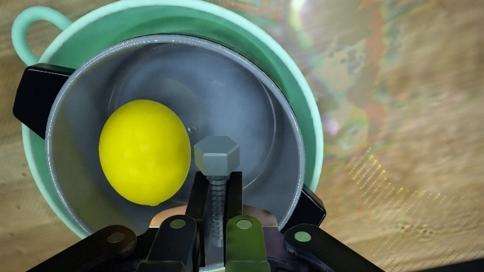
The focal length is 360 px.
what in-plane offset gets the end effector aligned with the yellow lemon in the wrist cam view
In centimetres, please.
3.9 centimeters left / 1.9 centimeters up
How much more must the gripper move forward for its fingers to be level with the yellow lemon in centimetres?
about 2.7 centimeters
